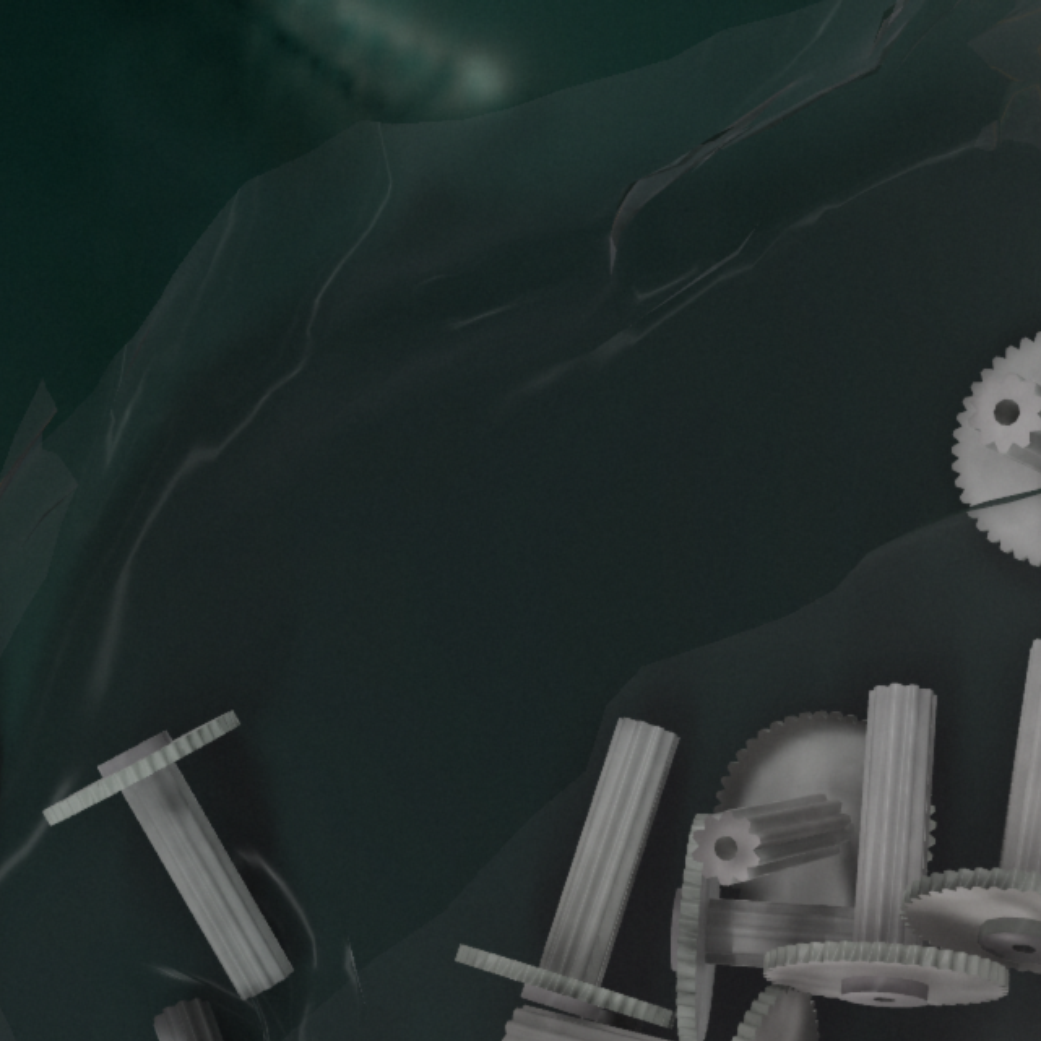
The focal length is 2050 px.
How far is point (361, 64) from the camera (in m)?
0.20
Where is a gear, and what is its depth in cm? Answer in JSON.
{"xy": [210, 866], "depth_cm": 20.4}
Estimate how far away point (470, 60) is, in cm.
19.9
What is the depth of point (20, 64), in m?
0.22
